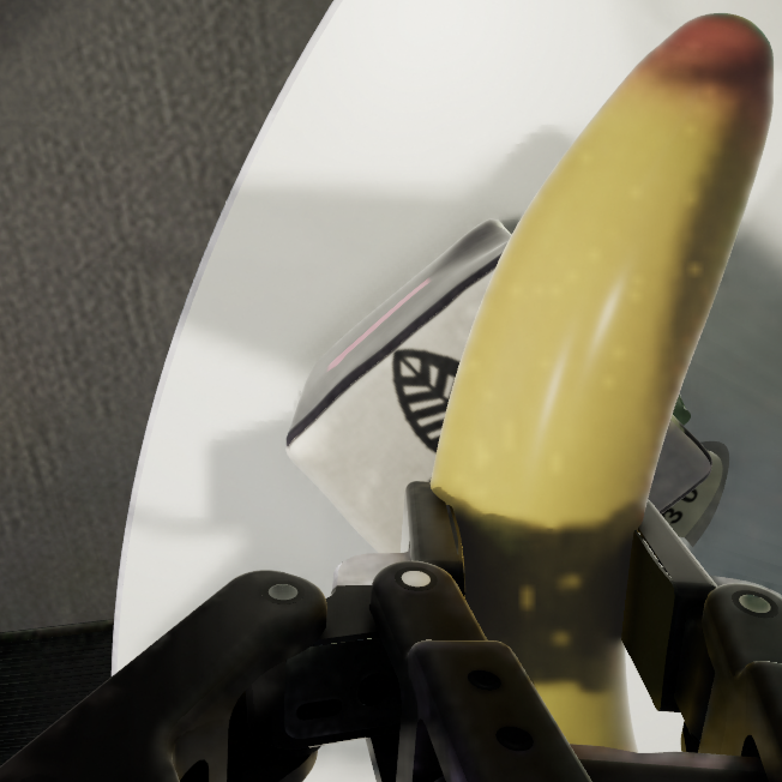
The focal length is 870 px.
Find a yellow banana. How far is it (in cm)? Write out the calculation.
Position in the image: (524, 501)
Opposite edges: (467, 340), (682, 385)
Span in the image = √((682 - 467)² + (385 - 340)²) = 220 px
Actual span ≈ 3.5 cm
Depth = focal length · actual span / span in the image = 870 · 3.5 / 220 = 13.8 cm
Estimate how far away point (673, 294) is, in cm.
13.3
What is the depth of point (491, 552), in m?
0.145
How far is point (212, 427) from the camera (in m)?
0.293
